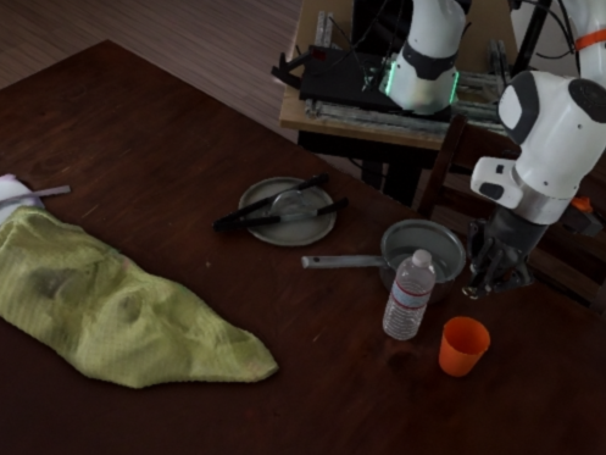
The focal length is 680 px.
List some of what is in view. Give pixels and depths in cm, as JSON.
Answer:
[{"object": "clear water bottle", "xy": [409, 317], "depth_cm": 112.0}, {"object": "orange cup", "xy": [455, 351], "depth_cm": 107.2}, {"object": "olive green cloth", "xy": [65, 298], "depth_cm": 113.7}, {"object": "silver lid", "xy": [306, 231], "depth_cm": 132.7}]

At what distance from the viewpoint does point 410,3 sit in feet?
5.225

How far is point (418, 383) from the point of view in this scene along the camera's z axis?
1120 mm

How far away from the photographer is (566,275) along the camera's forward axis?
92.66 inches

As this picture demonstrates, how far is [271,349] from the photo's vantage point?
1.143 meters

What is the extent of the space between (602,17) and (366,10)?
0.801 meters

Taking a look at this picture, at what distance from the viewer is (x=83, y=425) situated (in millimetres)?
1027

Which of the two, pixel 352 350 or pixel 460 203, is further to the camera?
pixel 460 203

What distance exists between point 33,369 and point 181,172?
501 mm

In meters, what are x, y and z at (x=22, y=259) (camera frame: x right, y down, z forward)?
(-0.449, 0.051, 1.125)

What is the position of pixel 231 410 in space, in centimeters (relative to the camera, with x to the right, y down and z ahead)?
(-11.0, 28.3, 106.1)

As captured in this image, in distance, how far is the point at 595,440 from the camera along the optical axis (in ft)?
3.518

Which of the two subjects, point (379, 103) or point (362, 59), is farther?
point (362, 59)

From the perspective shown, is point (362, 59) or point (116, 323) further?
point (362, 59)

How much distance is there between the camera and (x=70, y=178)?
1380 millimetres

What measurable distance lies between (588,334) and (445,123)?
0.575 m

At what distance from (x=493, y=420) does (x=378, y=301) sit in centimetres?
28.6

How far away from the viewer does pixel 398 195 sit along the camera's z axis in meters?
1.709
